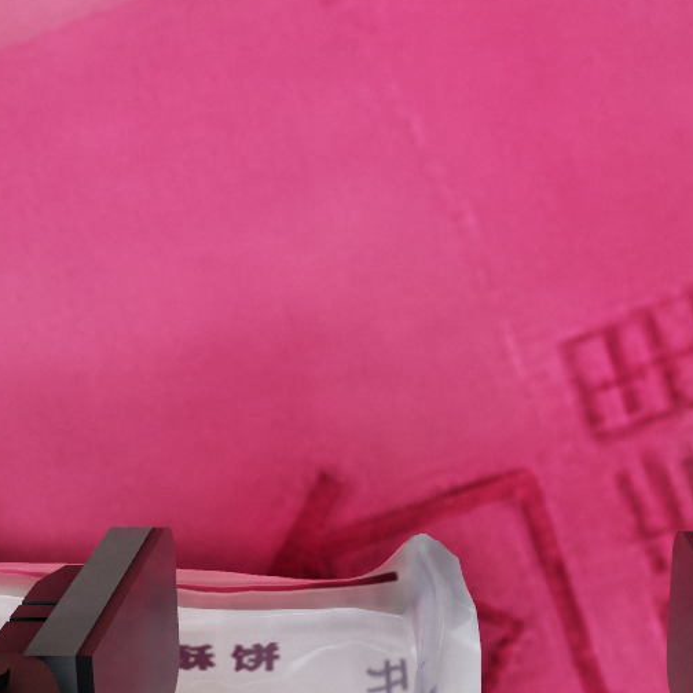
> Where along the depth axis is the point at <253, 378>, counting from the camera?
0.210 metres
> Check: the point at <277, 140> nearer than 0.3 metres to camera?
yes
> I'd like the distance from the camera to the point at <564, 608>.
0.214 metres
